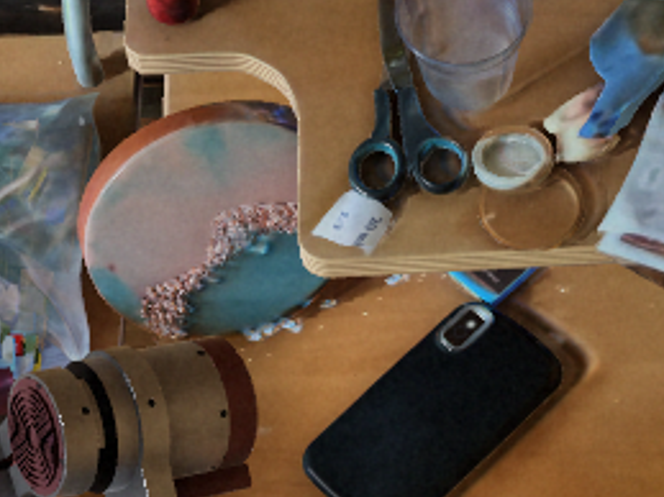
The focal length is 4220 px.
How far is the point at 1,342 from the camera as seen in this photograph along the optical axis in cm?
255.6

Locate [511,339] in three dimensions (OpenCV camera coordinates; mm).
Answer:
(106, 54, 2479)

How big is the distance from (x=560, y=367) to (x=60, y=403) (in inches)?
20.97

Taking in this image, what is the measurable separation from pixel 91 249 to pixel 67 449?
17.46 inches

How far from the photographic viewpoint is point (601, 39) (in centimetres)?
239.1

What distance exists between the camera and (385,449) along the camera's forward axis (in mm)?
2445

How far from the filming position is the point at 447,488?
2431 mm

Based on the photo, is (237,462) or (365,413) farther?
(365,413)

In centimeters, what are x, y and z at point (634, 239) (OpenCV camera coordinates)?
(16.7, -0.5, 232.8)

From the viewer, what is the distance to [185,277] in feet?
8.083

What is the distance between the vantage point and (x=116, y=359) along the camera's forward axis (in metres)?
2.030

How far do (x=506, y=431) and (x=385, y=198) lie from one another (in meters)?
0.179

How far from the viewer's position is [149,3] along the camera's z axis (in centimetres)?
243.1

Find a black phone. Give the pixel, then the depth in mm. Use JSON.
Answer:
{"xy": [396, 434], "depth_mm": 2450}

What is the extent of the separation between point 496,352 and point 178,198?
8.31 inches

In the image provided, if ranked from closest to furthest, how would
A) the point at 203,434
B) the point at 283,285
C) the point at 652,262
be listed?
the point at 203,434
the point at 652,262
the point at 283,285

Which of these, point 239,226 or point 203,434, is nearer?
point 203,434

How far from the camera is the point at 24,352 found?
257.4 centimetres

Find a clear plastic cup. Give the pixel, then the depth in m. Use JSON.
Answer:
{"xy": [457, 62], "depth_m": 2.407}
